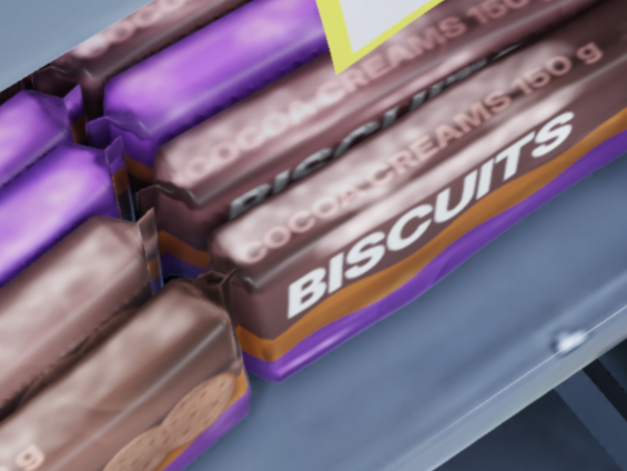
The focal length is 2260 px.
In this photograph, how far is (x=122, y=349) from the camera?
721 millimetres

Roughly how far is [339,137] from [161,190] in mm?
64

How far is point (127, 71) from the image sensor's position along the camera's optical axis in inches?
30.06

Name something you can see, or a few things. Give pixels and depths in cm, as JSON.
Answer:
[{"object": "cocoa biscuit pack", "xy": [418, 180], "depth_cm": 74.9}]

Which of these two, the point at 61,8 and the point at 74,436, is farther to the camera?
the point at 74,436

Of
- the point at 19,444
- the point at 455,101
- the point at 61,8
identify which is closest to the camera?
the point at 61,8

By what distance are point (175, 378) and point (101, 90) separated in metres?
0.110

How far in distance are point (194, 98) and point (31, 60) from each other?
1.098ft

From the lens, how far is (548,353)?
785mm

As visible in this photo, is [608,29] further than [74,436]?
Yes

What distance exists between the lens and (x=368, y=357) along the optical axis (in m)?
0.786

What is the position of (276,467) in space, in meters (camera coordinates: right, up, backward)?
(-0.012, -0.079, -0.767)

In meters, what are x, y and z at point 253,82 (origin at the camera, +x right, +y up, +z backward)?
(-0.020, 0.052, -0.766)

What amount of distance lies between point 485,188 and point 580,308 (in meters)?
0.058

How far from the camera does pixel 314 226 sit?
2.424ft

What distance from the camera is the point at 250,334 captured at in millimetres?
758

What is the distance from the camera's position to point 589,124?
0.785 meters

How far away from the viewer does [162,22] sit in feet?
2.529
